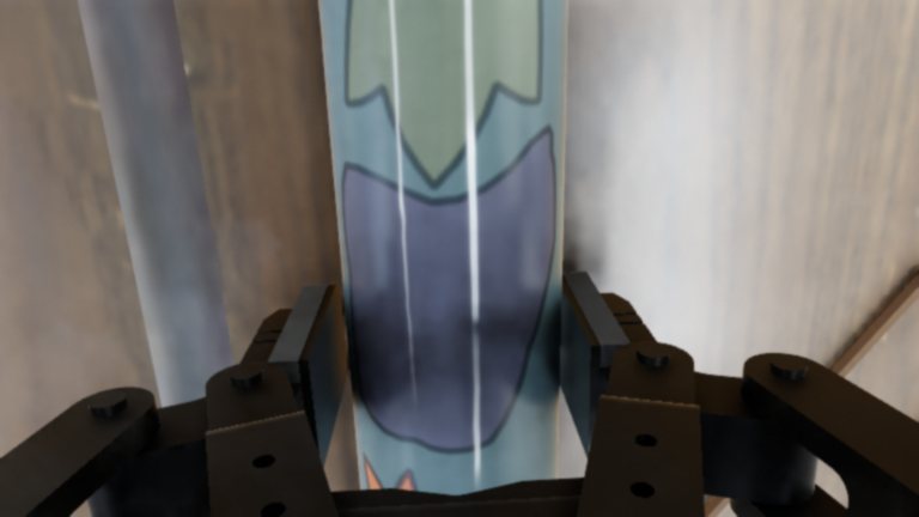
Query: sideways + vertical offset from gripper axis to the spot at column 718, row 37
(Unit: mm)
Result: Go 56 millimetres right and 57 millimetres up.
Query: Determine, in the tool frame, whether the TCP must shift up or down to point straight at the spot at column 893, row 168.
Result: You'd move up.
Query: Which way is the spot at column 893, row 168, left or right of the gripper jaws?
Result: Should be right.
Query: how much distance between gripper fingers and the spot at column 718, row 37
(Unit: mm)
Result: The gap is 81 millimetres.
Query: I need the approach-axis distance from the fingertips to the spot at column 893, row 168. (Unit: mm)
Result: 16 millimetres in the pointing direction.
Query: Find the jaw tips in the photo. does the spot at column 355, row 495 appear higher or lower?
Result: In the photo, the spot at column 355, row 495 appears lower than the jaw tips.
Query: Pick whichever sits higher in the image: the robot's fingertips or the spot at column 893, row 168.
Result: In the image, the spot at column 893, row 168 appears higher than the robot's fingertips.
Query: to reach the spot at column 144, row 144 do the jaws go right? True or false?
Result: False.
